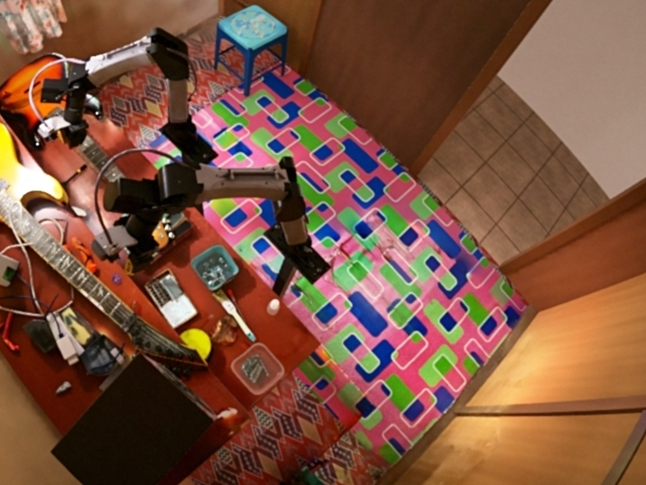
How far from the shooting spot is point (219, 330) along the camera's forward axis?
3.842 feet

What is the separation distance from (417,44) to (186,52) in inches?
48.27

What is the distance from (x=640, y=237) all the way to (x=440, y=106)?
1.072m

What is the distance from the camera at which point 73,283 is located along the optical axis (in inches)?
32.89

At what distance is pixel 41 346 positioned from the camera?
2.619 feet

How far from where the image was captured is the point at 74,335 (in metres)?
0.839

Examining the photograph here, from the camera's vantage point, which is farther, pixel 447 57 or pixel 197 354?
pixel 447 57

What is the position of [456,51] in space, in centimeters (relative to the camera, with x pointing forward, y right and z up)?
(174.9, 58.5, 82.0)

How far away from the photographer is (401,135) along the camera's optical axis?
2377 mm

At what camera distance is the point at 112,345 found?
83.1 centimetres

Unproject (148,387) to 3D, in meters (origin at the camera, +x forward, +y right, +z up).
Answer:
(0.610, -0.263, -0.218)

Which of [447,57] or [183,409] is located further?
[447,57]

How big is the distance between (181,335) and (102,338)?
30.1 centimetres

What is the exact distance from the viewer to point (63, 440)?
0.548 meters

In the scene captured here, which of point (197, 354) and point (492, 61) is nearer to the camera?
point (197, 354)

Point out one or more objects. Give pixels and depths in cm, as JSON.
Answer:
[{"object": "clear plastic container", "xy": [277, 369], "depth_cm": 117.4}, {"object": "blue plastic stool", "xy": [261, 29], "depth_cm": 219.7}, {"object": "speaker", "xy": [125, 415], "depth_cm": 58.6}]

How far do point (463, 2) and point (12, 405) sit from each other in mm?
1954

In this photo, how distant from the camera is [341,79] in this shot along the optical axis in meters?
2.403
